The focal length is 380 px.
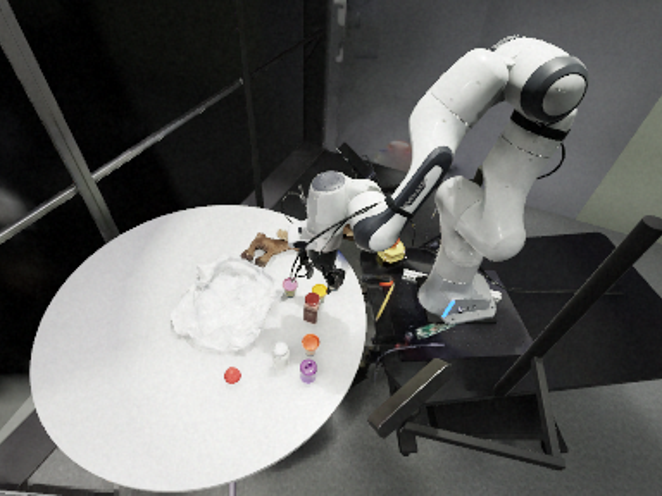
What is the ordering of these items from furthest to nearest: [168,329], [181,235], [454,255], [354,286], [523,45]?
[181,235]
[354,286]
[168,329]
[454,255]
[523,45]

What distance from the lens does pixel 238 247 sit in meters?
1.359

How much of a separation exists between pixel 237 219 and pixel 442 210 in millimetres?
811

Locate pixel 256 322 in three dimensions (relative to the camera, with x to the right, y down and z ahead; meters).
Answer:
(-0.220, 0.219, 1.090)

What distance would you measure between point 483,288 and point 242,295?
2.399ft

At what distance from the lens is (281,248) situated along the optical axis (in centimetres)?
131.9

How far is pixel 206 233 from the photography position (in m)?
1.397

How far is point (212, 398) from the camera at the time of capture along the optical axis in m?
0.975

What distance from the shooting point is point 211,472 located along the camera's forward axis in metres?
0.858

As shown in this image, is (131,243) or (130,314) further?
(131,243)

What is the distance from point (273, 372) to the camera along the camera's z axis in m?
1.037

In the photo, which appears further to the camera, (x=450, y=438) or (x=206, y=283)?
(x=206, y=283)

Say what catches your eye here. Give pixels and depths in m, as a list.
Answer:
- brown plush animal (261,243): 1.318 m
- white plastic bag (226,285): 1.227 m

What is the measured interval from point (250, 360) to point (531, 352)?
704 millimetres

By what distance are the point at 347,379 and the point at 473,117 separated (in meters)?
0.718

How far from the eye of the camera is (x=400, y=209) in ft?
2.453

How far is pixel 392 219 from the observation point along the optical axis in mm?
758

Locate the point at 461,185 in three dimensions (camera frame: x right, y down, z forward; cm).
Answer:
(31.6, -15.3, 94.4)
